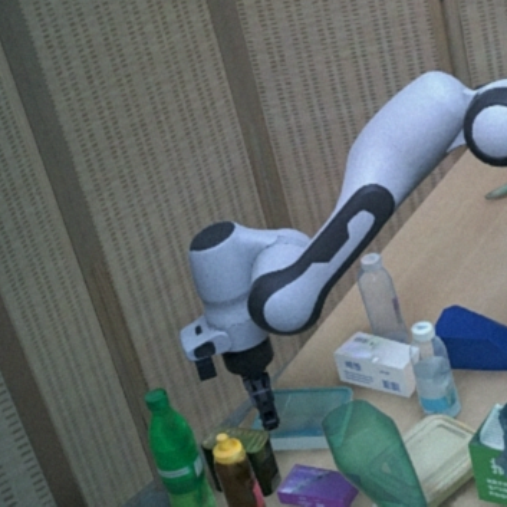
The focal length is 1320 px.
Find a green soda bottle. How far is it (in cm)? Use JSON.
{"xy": [170, 447], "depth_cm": 179.8}
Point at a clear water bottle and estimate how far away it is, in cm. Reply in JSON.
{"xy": [438, 397], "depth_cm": 195.0}
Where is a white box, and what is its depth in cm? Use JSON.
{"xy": [377, 361], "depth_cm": 204.7}
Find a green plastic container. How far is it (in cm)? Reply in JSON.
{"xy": [387, 483], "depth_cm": 171.7}
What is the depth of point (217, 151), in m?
3.059
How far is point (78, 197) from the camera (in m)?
2.812
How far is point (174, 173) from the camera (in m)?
2.983
